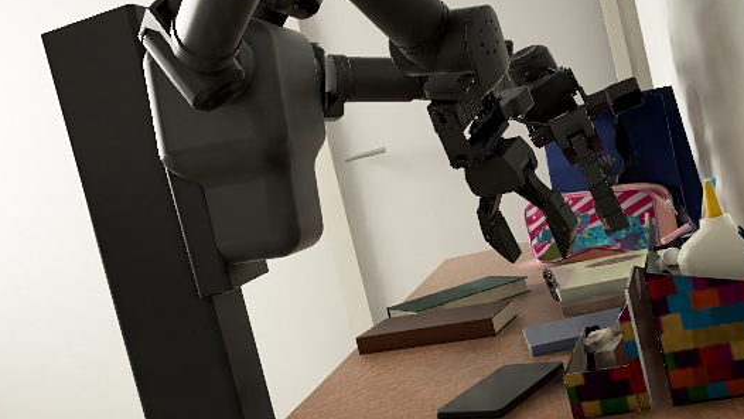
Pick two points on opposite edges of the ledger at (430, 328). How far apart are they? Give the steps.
True span ~ 21.9 cm
Edge pixels: (356, 340), (517, 315)
Apparent span = sqrt((517 - 356)**2 + (340 - 315)**2) = 163 px
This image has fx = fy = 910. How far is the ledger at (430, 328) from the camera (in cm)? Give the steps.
Depth = focal length * true span / apparent span = 910 * 21.9 / 163 = 122.3 cm
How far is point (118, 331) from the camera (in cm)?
298.3
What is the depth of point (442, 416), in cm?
84.7
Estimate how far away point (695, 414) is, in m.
0.703
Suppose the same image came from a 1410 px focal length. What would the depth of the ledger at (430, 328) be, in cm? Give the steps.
Depth = focal length * true span / apparent span = 1410 * 21.9 / 163 = 189.4 cm
